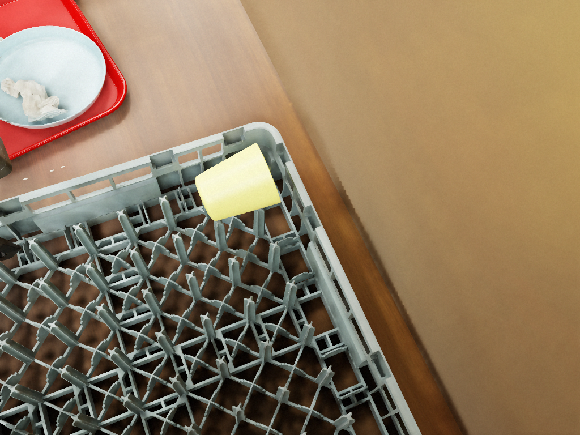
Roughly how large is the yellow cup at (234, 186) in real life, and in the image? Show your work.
True size ≈ 8.4 cm
Opposite edges: (202, 201), (270, 171)
Size in pixels = √((270 − 202)² + (201 − 171)²) = 74 px
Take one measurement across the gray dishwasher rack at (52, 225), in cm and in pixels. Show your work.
True size ≈ 33.3 cm
Opposite edges: (210, 135), (210, 409)
Size in pixels = 409 − 135 = 274 px
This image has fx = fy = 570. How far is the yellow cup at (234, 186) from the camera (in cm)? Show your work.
Depth = focal length × true size ÷ size in pixels = 570 × 8.4 ÷ 74 = 64.7 cm
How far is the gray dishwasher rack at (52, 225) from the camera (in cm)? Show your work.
Depth = focal length × true size ÷ size in pixels = 570 × 33.3 ÷ 274 = 69.3 cm
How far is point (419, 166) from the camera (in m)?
0.56
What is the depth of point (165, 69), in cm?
89.7
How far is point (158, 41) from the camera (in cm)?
92.0
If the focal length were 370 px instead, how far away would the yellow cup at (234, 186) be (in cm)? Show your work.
Depth = focal length × true size ÷ size in pixels = 370 × 8.4 ÷ 74 = 42.0 cm
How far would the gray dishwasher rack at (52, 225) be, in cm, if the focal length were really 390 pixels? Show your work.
Depth = focal length × true size ÷ size in pixels = 390 × 33.3 ÷ 274 = 47.4 cm
